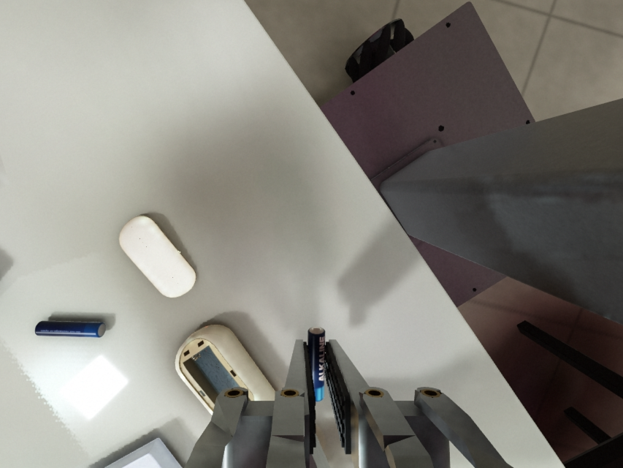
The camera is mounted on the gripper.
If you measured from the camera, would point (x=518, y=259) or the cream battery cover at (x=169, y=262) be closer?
the cream battery cover at (x=169, y=262)

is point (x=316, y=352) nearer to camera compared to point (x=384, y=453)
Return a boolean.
false

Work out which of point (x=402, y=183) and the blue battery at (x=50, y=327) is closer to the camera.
the blue battery at (x=50, y=327)

